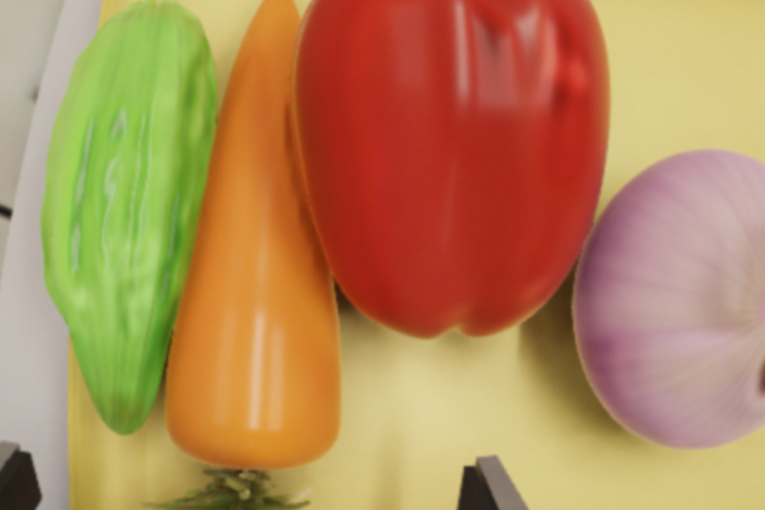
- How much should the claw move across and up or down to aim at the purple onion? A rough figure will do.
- Right 9 cm and up 4 cm
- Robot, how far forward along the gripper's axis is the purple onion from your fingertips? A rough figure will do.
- 2 cm
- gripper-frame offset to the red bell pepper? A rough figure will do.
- Right 3 cm, up 7 cm and forward 2 cm
